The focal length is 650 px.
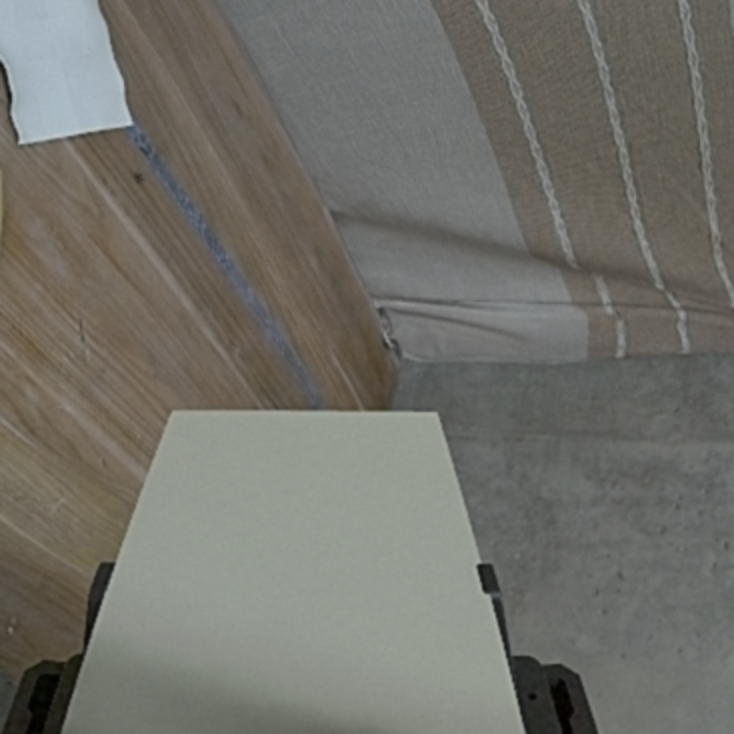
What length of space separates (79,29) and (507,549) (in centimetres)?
83.4

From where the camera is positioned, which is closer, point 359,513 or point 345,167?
point 359,513

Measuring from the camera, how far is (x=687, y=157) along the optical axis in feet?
2.412

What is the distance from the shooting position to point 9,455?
1.396 feet

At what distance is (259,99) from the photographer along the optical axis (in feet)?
2.547

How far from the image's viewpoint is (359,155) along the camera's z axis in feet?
2.815

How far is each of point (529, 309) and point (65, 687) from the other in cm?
95.0

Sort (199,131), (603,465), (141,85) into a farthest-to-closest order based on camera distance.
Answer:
(603,465) → (199,131) → (141,85)

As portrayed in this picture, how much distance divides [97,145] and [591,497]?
31.09 inches

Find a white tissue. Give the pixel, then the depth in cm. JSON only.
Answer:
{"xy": [79, 91], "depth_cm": 49.7}

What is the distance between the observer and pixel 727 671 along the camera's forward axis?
685mm

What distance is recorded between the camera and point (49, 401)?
0.466 meters

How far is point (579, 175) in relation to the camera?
807 mm

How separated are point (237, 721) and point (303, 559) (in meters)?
0.043

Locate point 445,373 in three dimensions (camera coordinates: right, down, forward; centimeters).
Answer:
(13.8, 1.0, 114.2)

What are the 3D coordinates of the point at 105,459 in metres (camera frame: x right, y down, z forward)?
(-0.224, 0.076, 0.519)

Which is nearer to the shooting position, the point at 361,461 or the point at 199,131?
the point at 361,461

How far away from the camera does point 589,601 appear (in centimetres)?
81.0
